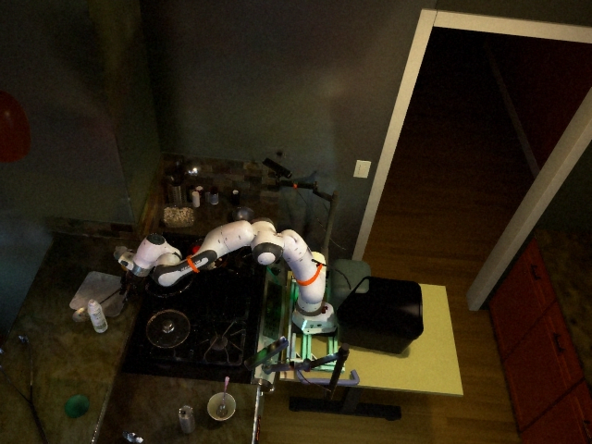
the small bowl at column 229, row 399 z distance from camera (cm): 209
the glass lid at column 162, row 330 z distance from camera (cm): 222
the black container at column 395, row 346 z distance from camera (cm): 239
